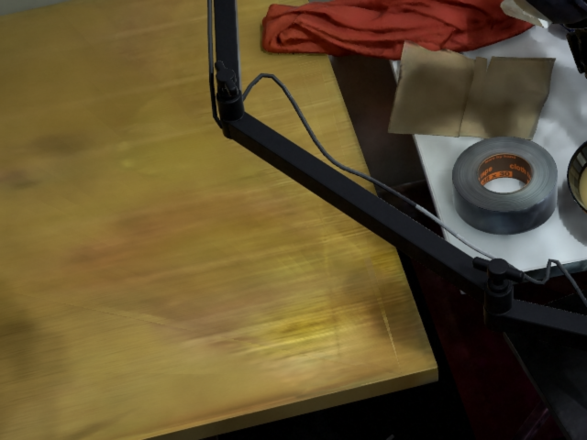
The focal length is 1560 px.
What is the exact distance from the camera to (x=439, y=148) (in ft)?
7.472

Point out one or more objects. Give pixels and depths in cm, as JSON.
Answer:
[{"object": "grey tape roll", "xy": [468, 203], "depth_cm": 213.7}, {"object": "creased brown sheet", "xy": [515, 91], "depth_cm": 233.3}]

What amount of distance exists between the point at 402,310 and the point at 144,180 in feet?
1.510

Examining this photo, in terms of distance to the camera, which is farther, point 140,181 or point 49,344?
point 140,181

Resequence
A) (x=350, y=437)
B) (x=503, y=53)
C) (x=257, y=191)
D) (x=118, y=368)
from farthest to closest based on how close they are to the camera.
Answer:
1. (x=350, y=437)
2. (x=503, y=53)
3. (x=257, y=191)
4. (x=118, y=368)

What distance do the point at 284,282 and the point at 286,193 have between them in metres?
0.168

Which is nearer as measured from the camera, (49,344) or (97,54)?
(49,344)

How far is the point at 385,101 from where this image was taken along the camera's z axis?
2.924 meters

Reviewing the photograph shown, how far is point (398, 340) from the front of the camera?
6.703 feet

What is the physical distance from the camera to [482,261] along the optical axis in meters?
1.256

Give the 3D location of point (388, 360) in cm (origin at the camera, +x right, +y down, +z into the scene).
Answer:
(12.3, 18.3, 202.2)

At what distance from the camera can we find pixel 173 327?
209.7cm

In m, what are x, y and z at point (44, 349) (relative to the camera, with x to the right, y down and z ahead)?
(-0.335, 0.174, 2.094)

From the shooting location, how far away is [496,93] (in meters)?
2.336

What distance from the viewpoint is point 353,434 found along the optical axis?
282.3 centimetres

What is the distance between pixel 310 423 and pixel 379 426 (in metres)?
0.126

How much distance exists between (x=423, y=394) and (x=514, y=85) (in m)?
0.747

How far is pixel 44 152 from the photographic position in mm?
2355
